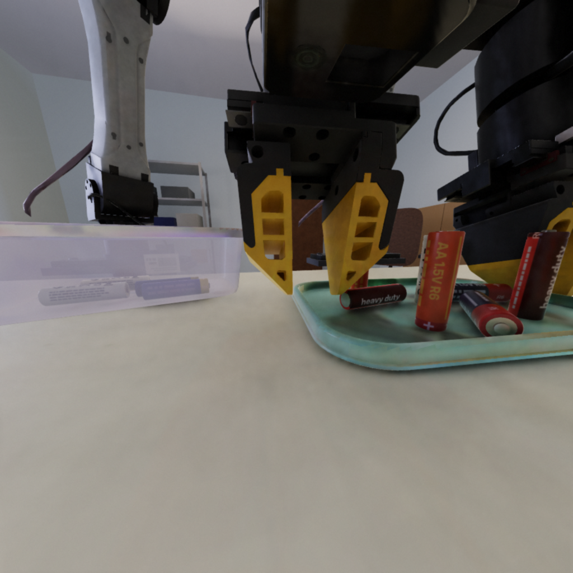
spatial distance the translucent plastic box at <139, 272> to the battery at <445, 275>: 0.18 meters
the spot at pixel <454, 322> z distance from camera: 0.11 meters
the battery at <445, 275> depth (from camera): 0.09 meters
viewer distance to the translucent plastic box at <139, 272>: 0.13 meters
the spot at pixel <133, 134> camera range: 0.27 meters
